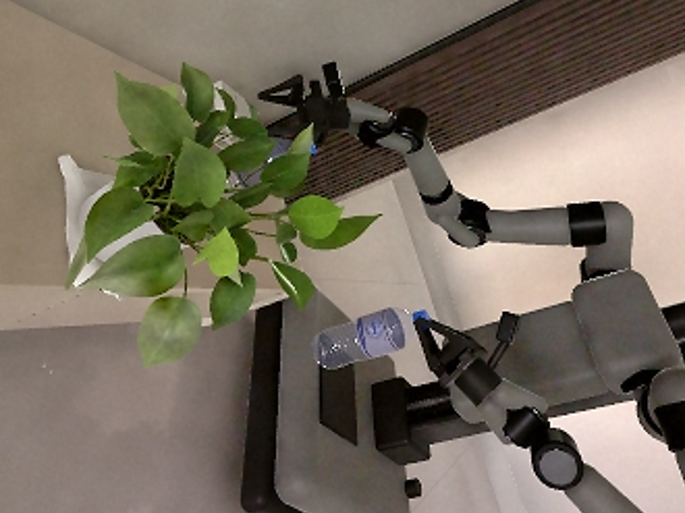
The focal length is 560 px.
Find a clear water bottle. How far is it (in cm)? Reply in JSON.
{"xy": [387, 335], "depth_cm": 85.5}
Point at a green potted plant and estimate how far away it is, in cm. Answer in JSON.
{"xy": [125, 219], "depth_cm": 45.4}
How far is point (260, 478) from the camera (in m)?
1.025
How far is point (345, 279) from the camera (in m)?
1.965
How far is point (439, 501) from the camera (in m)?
1.965
